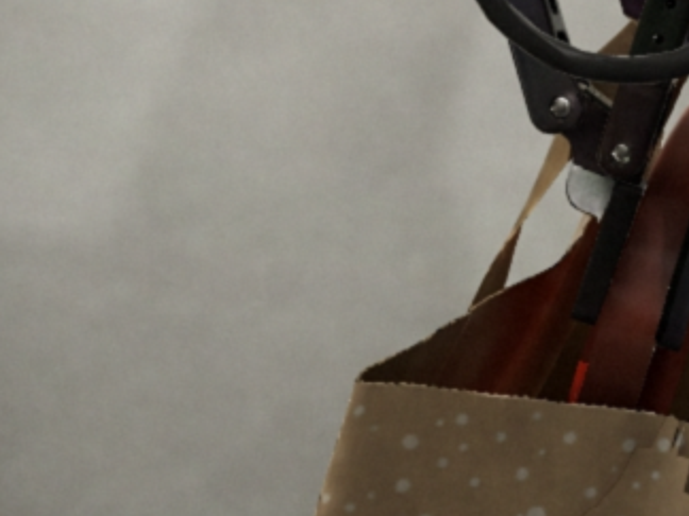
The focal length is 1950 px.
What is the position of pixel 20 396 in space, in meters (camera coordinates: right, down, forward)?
(-0.155, 0.066, 0.943)

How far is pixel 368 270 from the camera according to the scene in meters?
0.90

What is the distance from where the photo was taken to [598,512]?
0.48 metres

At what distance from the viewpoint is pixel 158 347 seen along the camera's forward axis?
926 mm

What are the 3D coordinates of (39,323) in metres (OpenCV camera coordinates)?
(-0.144, 0.031, 0.930)

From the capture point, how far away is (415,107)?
0.87m

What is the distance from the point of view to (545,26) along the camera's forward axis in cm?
47.9

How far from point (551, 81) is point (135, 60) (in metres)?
0.43

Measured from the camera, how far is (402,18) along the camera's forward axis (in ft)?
2.83

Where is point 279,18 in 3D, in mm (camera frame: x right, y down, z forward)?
(-29, -108, 870)

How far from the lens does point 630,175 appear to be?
18.87 inches

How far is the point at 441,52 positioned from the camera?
0.86 m

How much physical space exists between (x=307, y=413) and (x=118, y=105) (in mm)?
170

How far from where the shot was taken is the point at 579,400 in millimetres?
489
